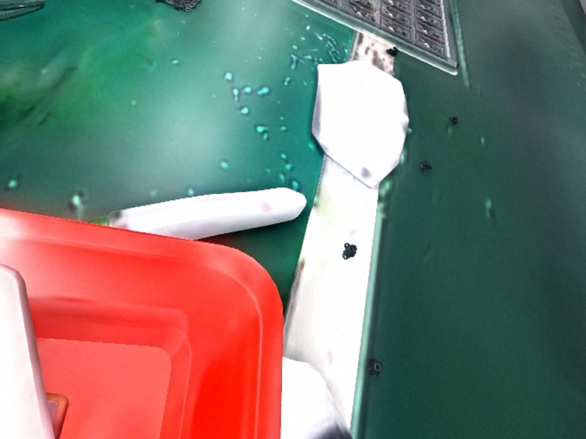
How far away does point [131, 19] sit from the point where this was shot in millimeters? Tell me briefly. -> Estimated at 262 mm.
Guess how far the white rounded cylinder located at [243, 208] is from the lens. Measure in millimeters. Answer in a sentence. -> It's 193 mm away.
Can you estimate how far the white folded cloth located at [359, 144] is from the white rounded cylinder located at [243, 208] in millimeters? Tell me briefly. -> 137 mm
